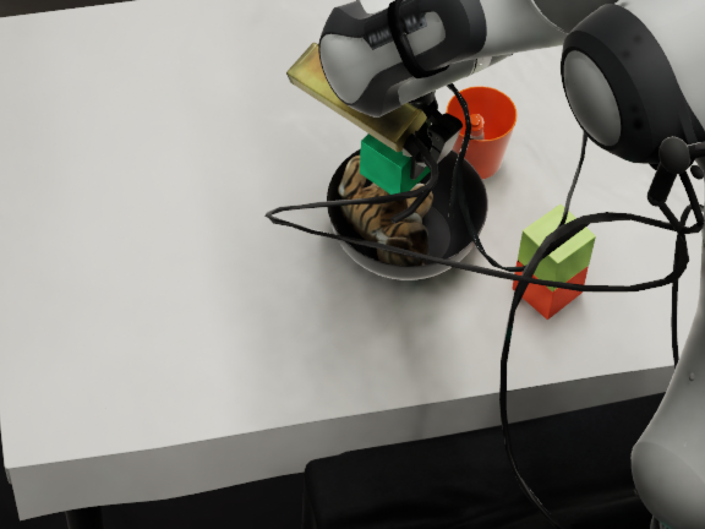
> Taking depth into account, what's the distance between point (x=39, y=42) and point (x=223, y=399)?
0.53 meters
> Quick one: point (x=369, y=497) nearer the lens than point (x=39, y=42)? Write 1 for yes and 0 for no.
1
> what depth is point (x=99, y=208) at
2.08 meters
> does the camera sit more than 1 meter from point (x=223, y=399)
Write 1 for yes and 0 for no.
1
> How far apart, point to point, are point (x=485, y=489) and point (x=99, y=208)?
0.54 meters
